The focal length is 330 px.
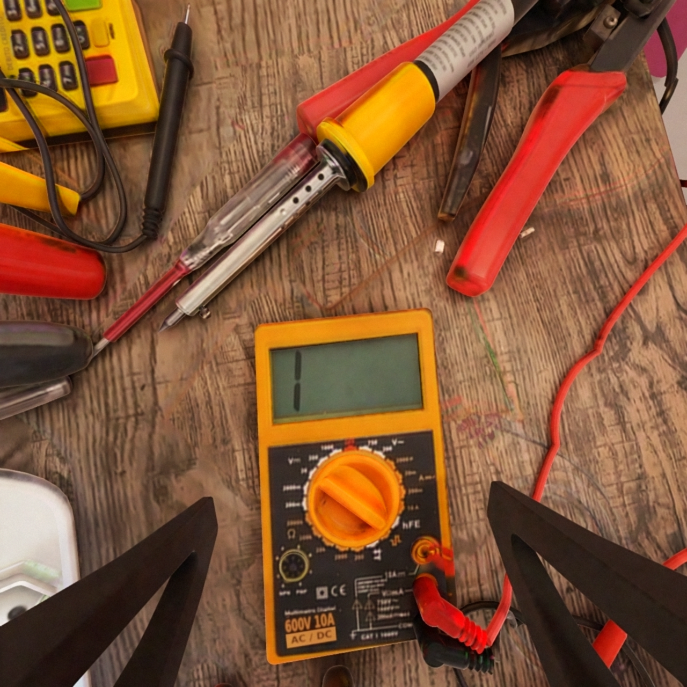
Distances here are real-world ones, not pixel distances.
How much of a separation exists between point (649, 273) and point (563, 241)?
3.9cm

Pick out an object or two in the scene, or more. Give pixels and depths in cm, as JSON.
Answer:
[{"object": "soldering iron", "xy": [397, 99], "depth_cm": 12.6}, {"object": "yellow multimeter", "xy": [353, 493], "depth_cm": 12.3}, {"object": "red screwdriver", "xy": [20, 261], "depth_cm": 11.7}, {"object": "test screwdriver", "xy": [285, 173], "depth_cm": 14.2}, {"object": "grey screwdriver", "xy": [19, 356], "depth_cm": 11.8}, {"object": "black tester probe", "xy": [161, 166], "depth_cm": 14.9}]

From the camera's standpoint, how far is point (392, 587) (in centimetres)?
12.0

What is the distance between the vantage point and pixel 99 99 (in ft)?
0.470

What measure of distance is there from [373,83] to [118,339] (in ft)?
0.519

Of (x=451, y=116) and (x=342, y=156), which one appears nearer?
(x=342, y=156)

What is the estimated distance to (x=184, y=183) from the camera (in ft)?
0.514

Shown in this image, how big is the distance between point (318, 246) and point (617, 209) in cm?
14.2

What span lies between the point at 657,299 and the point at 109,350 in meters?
0.252

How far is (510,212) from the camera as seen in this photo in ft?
0.438

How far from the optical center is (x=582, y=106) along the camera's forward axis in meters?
0.136

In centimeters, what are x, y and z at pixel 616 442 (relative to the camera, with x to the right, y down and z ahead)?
(12.1, 4.4, 14.6)

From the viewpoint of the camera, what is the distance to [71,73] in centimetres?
14.3

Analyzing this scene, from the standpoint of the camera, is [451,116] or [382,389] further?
[451,116]

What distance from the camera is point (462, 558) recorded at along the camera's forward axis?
0.467ft

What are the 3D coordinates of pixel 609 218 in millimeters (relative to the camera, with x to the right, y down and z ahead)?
(125, -59, 154)

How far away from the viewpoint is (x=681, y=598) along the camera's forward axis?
52 mm
